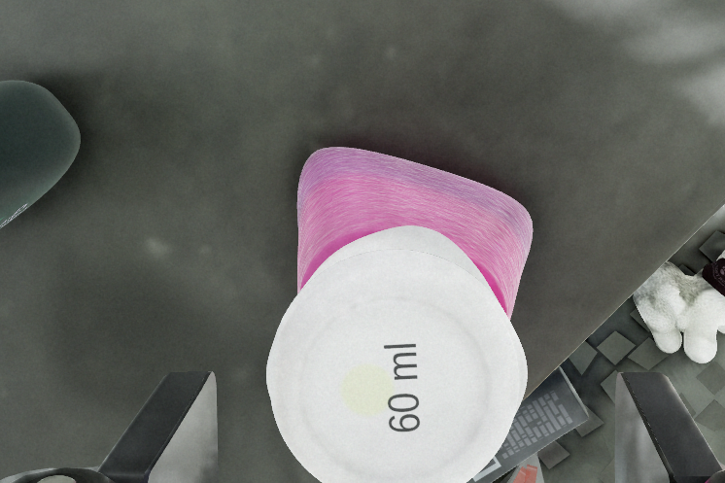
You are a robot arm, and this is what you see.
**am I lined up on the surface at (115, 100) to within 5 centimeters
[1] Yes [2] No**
2

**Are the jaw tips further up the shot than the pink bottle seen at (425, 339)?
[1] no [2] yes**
1

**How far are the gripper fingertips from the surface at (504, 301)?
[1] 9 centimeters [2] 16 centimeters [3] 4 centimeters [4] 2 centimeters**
3

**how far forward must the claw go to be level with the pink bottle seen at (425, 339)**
1 centimeter

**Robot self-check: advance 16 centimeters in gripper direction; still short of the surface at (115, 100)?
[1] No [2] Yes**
1

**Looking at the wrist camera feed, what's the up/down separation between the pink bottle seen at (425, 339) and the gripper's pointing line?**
up by 1 centimeter

